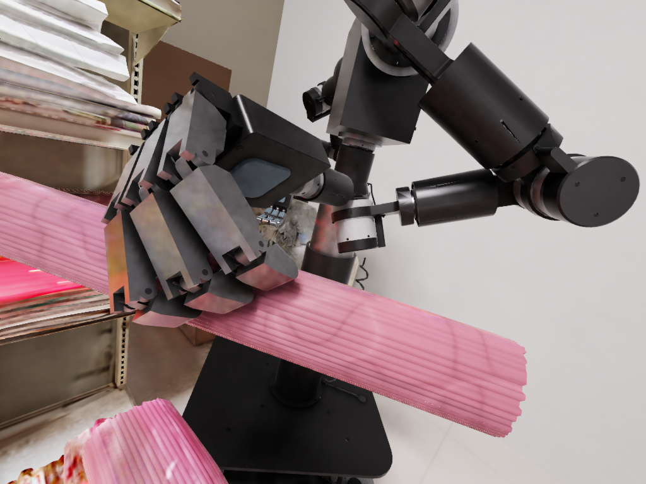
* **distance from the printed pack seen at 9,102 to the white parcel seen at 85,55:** 6.3 inches
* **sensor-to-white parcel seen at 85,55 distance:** 19.8 inches
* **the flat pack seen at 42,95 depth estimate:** 20.9 inches
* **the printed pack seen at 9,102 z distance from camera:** 19.8 inches
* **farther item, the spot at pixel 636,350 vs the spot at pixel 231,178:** the spot at pixel 636,350
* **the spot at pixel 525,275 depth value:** 54.2 inches
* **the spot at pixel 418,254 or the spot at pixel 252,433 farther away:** the spot at pixel 418,254
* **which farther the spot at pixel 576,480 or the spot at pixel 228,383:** the spot at pixel 576,480
